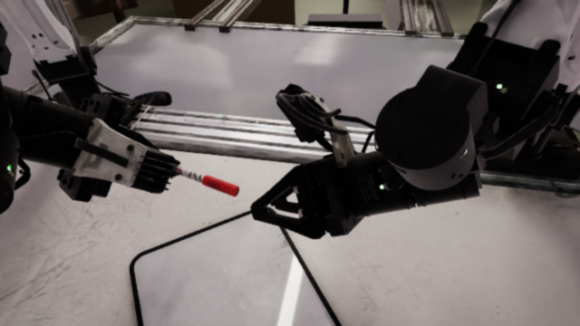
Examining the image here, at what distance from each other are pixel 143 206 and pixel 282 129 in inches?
10.93

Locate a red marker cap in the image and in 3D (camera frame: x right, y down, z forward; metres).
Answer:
(211, 183), at (-0.086, 0.022, 0.388)

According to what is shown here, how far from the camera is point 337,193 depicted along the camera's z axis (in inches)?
11.68

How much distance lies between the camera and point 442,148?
21.1 centimetres

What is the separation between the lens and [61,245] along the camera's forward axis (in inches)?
20.07

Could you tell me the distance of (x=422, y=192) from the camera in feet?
0.935

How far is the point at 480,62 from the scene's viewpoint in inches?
10.97

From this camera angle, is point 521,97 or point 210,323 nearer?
point 521,97

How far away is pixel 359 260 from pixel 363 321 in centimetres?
8.1

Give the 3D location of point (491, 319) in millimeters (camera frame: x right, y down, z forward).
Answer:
(234, 182, 410)

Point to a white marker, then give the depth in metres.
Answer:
[182, 172], 0.405 metres

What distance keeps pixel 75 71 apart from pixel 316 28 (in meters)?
0.645

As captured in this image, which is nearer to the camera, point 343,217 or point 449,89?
point 449,89

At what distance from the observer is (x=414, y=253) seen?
47.8 centimetres

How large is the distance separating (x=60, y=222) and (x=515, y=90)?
609 millimetres

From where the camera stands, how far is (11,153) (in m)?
0.258

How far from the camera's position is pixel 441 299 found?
42.9cm

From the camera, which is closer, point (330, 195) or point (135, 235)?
point (330, 195)

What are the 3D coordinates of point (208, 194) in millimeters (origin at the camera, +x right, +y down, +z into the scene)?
(-132, 51, 573)
